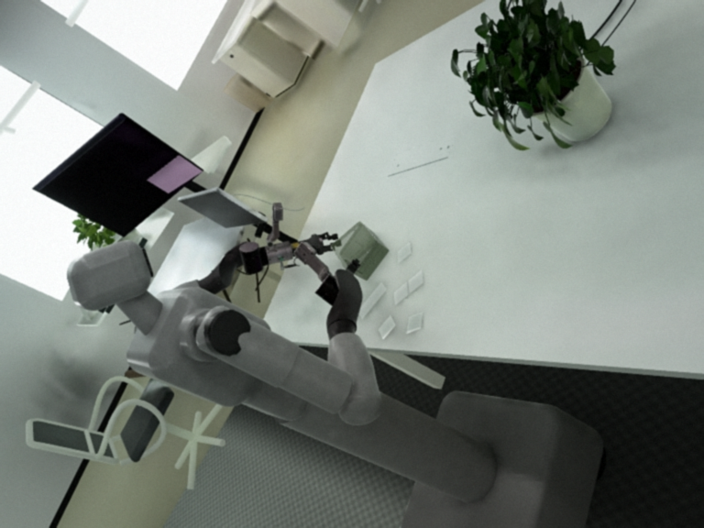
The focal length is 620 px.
Q1. Order the green plant at 544,74 and the surface at 577,421 by distance to the camera: which is closest?
A1. The green plant at 544,74, it seems.

Q2. what is distance of the clear flat plate at 415,283 to the camera
A2. Roughly 5.1 feet from the viewpoint.

Q3. depth check: the surface at 376,400 beyond the clear plastic box at 371,258? Return a boolean.
A3. false

Q4. Who is nearer to the camera, the surface at 261,360 or the surface at 394,428?
A4. The nearer one is the surface at 261,360.

Q5. The surface at 267,373 is how far from the camera?
A5. I'd say 3.7 feet.

